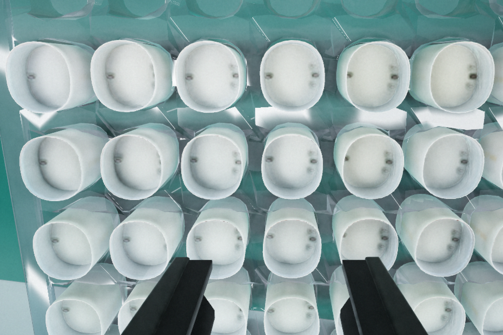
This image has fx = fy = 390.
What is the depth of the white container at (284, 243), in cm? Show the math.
Actual size ≈ 2.8 cm
Endpoints: (263, 243), (321, 243)
Size in the image = 321 − 263 = 58 px
Depth = focal length × actual size / size in the image = 390 × 2.8 / 58 = 18.8 cm
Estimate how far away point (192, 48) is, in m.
0.172
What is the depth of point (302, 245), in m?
0.197
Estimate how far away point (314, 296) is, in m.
0.204
